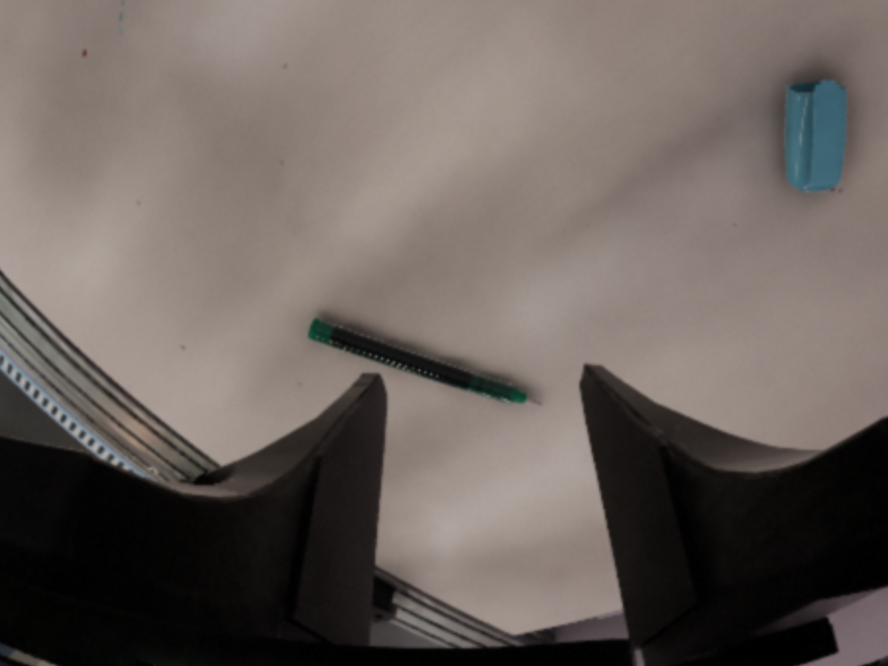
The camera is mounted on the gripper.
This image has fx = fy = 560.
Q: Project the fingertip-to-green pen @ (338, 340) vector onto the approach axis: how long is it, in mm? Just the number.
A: 86
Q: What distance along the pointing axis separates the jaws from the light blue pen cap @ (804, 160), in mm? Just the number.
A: 75
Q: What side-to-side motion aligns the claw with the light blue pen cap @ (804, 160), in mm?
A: 127 right
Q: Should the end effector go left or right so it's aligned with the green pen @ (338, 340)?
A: left
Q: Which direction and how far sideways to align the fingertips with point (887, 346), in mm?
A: 218 right
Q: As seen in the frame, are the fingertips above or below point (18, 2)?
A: below
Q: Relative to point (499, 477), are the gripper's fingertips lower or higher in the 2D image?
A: higher
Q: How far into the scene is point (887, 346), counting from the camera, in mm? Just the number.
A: 251
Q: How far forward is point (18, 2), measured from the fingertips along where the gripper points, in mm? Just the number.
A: 160
